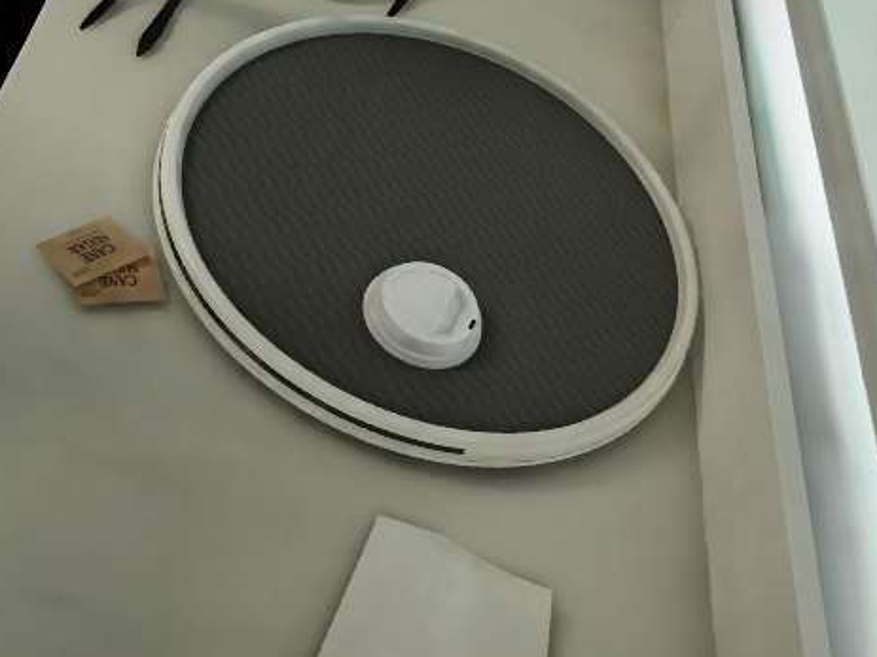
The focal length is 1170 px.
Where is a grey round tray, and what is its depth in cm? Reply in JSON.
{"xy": [385, 167], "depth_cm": 95.9}
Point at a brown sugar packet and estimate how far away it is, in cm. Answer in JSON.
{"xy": [141, 279], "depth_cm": 82.7}
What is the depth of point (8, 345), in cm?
76.5
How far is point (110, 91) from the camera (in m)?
0.94
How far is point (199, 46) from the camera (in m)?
1.01
